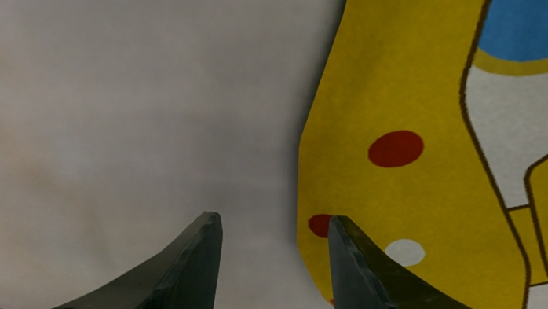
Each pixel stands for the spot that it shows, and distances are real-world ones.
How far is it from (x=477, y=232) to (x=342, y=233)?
6.2 centimetres

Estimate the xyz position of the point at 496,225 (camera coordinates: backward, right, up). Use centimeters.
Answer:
(-15.3, 7.4, -2.4)

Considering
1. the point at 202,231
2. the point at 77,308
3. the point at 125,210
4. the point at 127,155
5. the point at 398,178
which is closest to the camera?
the point at 77,308

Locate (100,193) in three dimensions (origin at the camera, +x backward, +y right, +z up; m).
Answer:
(-0.187, -0.072, -0.016)

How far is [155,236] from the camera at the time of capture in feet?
0.654

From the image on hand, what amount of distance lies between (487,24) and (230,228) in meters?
0.120

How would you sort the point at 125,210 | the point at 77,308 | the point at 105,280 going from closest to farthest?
the point at 77,308, the point at 125,210, the point at 105,280

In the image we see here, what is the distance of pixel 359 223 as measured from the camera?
6.36 inches

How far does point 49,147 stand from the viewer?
175 millimetres

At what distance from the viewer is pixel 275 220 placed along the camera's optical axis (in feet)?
0.585

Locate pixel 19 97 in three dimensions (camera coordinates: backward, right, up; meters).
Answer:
(-0.161, -0.091, 0.020)

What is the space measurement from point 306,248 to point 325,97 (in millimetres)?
67

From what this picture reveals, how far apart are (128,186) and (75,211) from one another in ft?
0.117

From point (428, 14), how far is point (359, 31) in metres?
0.017

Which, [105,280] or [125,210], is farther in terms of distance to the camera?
[105,280]

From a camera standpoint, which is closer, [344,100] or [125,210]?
[344,100]

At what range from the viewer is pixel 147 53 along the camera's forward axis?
139 millimetres

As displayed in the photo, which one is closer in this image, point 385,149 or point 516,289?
point 385,149

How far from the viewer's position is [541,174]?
13.8cm

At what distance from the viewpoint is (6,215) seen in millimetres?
210

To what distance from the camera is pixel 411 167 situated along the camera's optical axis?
143 millimetres

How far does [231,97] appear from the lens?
14.5 centimetres

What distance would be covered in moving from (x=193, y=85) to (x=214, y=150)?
0.027 metres
